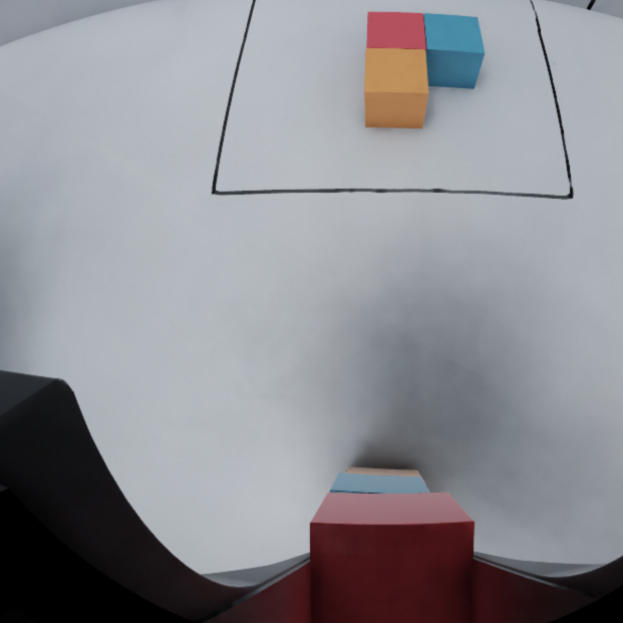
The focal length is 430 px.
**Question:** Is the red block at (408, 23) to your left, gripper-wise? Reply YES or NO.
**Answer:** NO

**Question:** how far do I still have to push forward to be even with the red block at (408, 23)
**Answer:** ~210 millimetres

